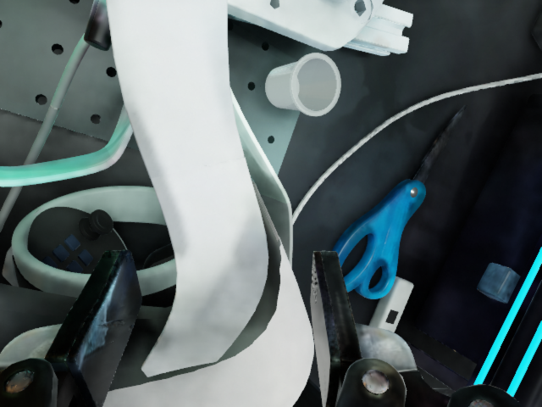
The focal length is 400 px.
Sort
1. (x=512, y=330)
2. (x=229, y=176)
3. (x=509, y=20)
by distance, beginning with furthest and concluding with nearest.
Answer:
1. (x=509, y=20)
2. (x=512, y=330)
3. (x=229, y=176)

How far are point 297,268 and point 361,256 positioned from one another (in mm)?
66

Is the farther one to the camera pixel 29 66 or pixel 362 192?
pixel 362 192

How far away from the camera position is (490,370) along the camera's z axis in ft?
0.955

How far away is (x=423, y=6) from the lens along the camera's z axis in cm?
32.2

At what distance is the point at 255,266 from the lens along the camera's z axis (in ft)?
0.435

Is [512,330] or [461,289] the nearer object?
[512,330]

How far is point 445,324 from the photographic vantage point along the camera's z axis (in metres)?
0.378

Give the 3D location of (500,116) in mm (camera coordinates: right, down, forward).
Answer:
(230, -87, 405)

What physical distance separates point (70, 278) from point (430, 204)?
32.2 centimetres

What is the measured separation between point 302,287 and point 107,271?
0.232 meters

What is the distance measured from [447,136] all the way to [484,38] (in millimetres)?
99

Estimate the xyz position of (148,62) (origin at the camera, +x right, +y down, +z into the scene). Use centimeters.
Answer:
(-3.2, -3.7, 10.6)

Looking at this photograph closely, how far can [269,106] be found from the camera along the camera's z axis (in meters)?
0.257

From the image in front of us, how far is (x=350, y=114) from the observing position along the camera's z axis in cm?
30.9

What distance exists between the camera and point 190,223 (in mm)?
128

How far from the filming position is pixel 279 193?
223 millimetres

